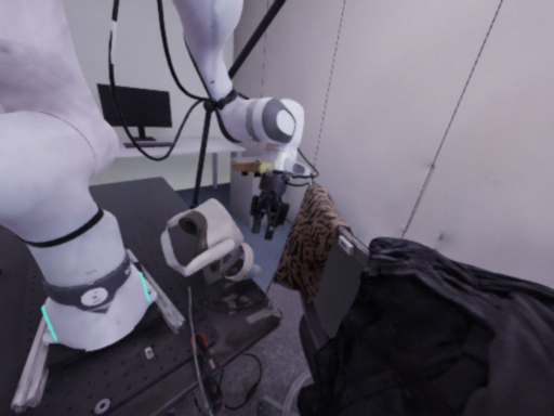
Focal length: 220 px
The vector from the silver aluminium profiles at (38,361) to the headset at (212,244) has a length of 13.5 in.
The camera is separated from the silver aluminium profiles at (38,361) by 15.0 in.
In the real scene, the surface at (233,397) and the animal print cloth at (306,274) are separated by 41.4 in, point to point.
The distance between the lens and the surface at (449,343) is 6.2 in.
